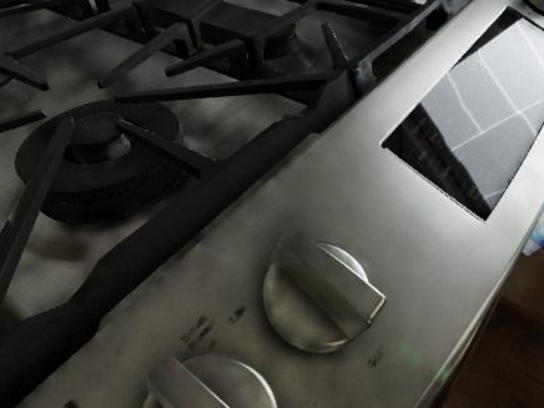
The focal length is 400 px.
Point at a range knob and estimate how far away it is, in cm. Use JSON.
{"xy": [315, 273], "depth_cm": 16.9}
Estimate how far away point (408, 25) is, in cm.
35.7
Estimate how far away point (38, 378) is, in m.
0.160
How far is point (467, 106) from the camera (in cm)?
32.4
